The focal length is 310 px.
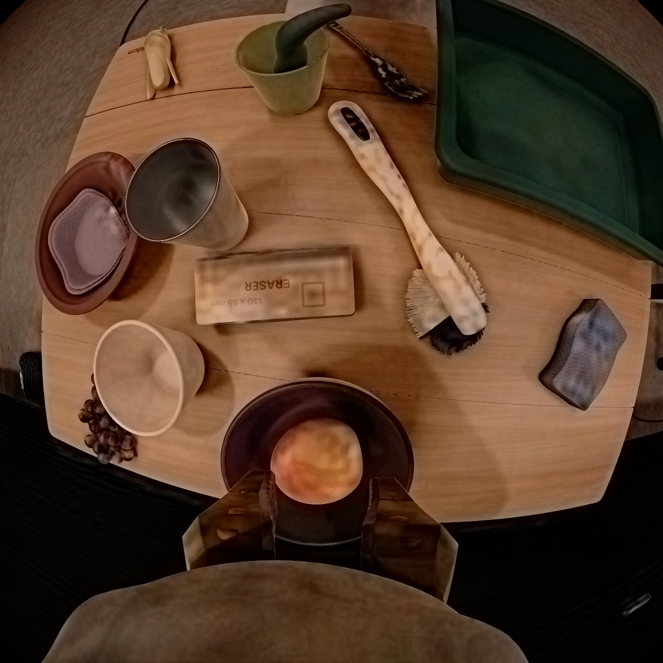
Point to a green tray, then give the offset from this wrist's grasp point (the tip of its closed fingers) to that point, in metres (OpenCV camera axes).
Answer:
(592, 178), offset (0.316, -0.276, 0.086)

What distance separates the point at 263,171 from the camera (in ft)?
0.85

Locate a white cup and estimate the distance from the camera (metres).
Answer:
(139, 375), 0.258 metres

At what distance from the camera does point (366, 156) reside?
0.783 ft

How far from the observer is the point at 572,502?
11.02 inches

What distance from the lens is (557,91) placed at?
23.7cm

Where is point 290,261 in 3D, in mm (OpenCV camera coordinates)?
(-32, -54, 235)

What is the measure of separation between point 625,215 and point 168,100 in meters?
0.57

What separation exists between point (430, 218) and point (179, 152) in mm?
214

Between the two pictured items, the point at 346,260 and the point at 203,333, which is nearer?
the point at 346,260

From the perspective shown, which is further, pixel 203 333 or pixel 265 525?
pixel 203 333

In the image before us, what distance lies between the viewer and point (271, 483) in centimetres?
13.9

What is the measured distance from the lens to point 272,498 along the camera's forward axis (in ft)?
0.46

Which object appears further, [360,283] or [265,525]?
[360,283]

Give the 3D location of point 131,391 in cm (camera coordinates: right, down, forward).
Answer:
(-18.4, 5.5, 24.1)

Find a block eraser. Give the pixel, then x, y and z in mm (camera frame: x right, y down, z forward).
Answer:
(320, 271), at (-8, -46, 235)

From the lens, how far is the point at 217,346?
0.27 meters

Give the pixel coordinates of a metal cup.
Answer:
(183, 205)

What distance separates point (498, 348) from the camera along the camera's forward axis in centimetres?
26.8

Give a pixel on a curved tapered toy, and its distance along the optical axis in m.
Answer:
(297, 26), 0.127 m

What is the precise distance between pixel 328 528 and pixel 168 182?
0.31 metres

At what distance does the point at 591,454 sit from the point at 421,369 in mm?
277

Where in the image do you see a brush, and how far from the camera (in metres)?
(456,325), 0.233 metres
